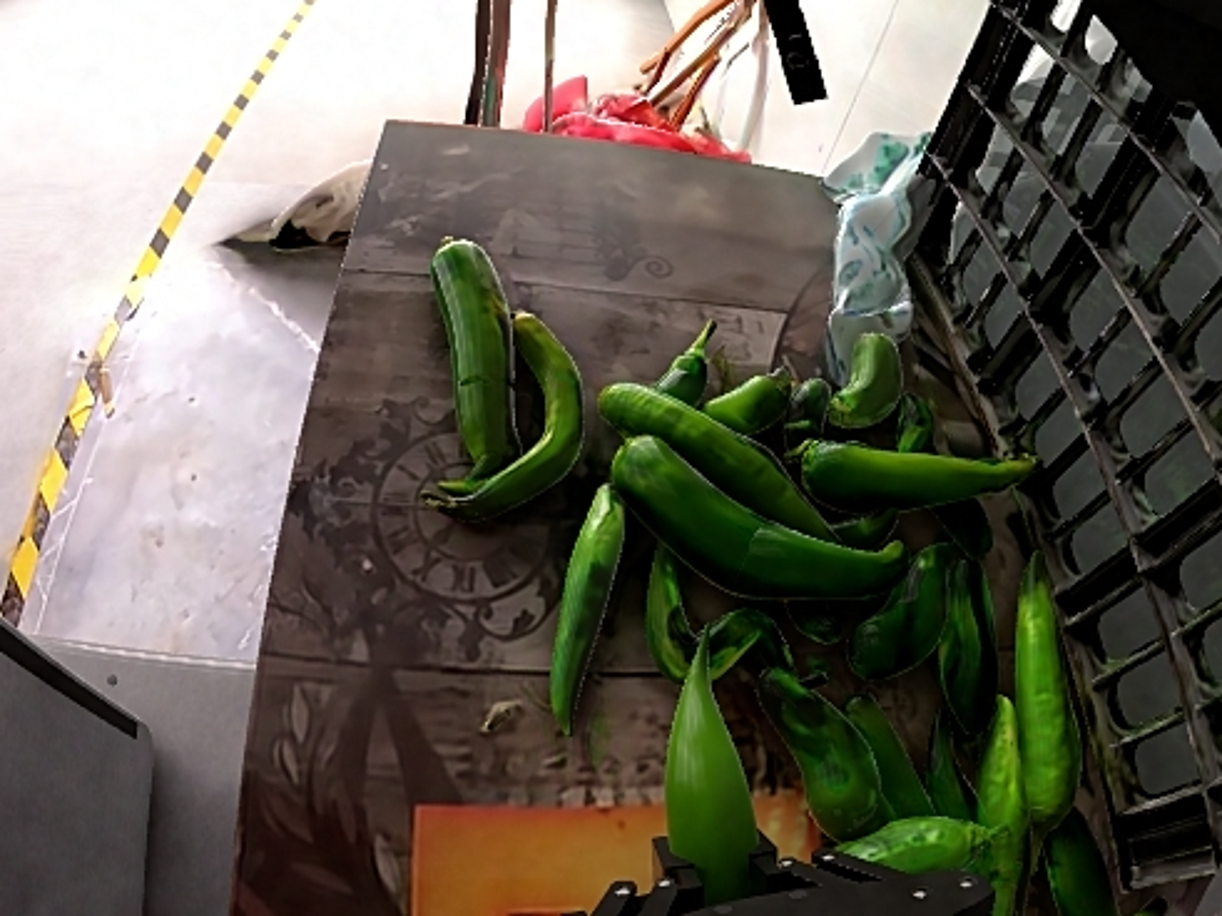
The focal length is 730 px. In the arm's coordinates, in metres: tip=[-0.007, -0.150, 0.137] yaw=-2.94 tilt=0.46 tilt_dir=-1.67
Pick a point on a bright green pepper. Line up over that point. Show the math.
Bright green pepper: pixel (1041, 678)
Going straight down, the gripper lands at: (653, 866)
Gap right in the picture ≈ 0.169 m
Gap up in the picture ≈ 0.038 m
Picture right, in the arm's axes = (cos(yaw), sin(yaw)) = (cos(-2.94), sin(-2.94)) = (-0.980, -0.200)
Picture up, in the arm's axes = (-sin(yaw), cos(yaw)) = (0.200, -0.980)
Move = gap right × picture right + gap up × picture up = 0.169 × (-0.980, -0.200) + 0.038 × (0.200, -0.980) = (-0.158, -0.071) m
Goal = tip + move = (-0.007, -0.150) + (-0.158, -0.071) = (-0.165, -0.221) m
Distance to move = √((-0.158)² + (-0.071)²) = 0.173 m
Lined up before the move (within 0.02 m)? 0.173 ≥ 0.02, so no
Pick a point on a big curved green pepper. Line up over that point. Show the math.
Big curved green pepper: pixel (710, 538)
Going straight down, the gripper lands at: (653, 866)
Gap right in the picture ≈ 0.028 m
Gap up in the picture ≈ 0.112 m
Picture right, in the arm's axes = (cos(yaw), sin(yaw)) = (cos(-2.94), sin(-2.94)) = (-0.980, -0.200)
Picture up, in the arm's axes = (-sin(yaw), cos(yaw)) = (0.200, -0.980)
Move = gap right × picture right + gap up × picture up = 0.028 × (-0.980, -0.200) + 0.112 × (0.200, -0.980) = (-0.005, -0.115) m
Goal = tip + move = (-0.007, -0.150) + (-0.005, -0.115) = (-0.012, -0.265) m
Distance to move = √((-0.005)² + (-0.115)²) = 0.115 m
Lined up before the move (within 0.02 m)? 0.115 ≥ 0.02, so no
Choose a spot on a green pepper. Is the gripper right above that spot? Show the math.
Green pepper: pixel (999, 800)
Going straight down, the gripper lands at: (653, 866)
Gap right in the picture ≈ 0.134 m
Gap up in the picture ≈ -0.005 m (measured parallel to the ground, though from here the point appears above the landing spot)
Picture right, in the arm's axes = (cos(yaw), sin(yaw)) = (cos(-2.94), sin(-2.94)) = (-0.980, -0.200)
Picture up, in the arm's axes = (-sin(yaw), cos(yaw)) = (0.200, -0.980)
Move = gap right × picture right + gap up × picture up = 0.134 × (-0.980, -0.200) + (-0.005) × (0.200, -0.980) = (-0.132, -0.022) m
Goal = tip + move = (-0.007, -0.150) + (-0.132, -0.022) = (-0.139, -0.172) m
Distance to move = √((-0.132)² + (-0.022)²) = 0.134 m
Lined up (within 0.02 m)? 0.134 ≥ 0.02, so no
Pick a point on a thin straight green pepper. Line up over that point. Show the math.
Thin straight green pepper: pixel (596, 553)
Going straight down, the gripper lands at: (653, 866)
Gap right in the picture ≈ -0.012 m
Gap up in the picture ≈ 0.112 m
Picture right, in the arm's axes = (cos(yaw), sin(yaw)) = (cos(-2.94), sin(-2.94)) = (-0.980, -0.200)
Picture up, in the arm's axes = (-sin(yaw), cos(yaw)) = (0.200, -0.980)
Move = gap right × picture right + gap up × picture up = -0.012 × (-0.980, -0.200) + 0.112 × (0.200, -0.980) = (0.034, -0.107) m
Goal = tip + move = (-0.007, -0.150) + (0.034, -0.107) = (0.027, -0.257) m
Distance to move = √(0.034² + (-0.107)²) = 0.112 m
Lined up before the move (within 0.02 m)? 0.112 ≥ 0.02, so no
